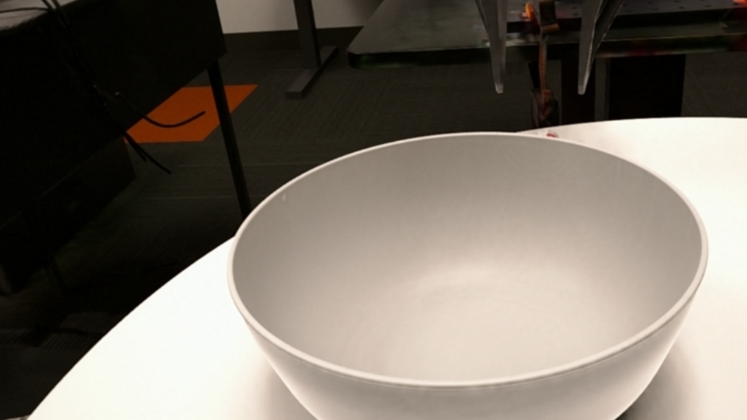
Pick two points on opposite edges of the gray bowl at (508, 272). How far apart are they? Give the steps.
Actual size ≈ 15.5 cm
Edges: (233, 300), (693, 300)
Size in the image = 693 − 233 = 460 px
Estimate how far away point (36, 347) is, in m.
1.52
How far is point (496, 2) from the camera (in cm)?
38.2
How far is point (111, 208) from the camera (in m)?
2.08
